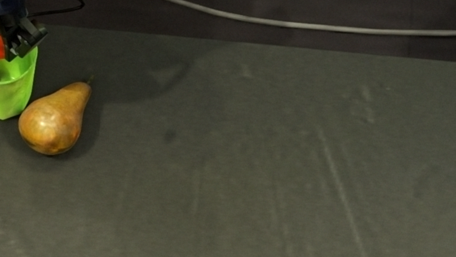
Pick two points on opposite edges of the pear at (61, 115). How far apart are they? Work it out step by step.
True span: about 6.3 cm
Edges: (52, 93), (74, 143)
Span in the image = sqrt((74 - 52)^2 + (143 - 93)^2) = 55 px
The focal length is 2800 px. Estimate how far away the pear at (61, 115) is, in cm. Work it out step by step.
Distance from the camera = focal length * true span / span in the image = 2800 * 6.3 / 55 = 320.7 cm
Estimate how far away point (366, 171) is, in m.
3.25
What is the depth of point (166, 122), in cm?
327.9
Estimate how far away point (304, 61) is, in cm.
331.8
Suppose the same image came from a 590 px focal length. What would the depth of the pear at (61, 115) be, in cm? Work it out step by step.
Distance from the camera = focal length * true span / span in the image = 590 * 6.3 / 55 = 67.6 cm
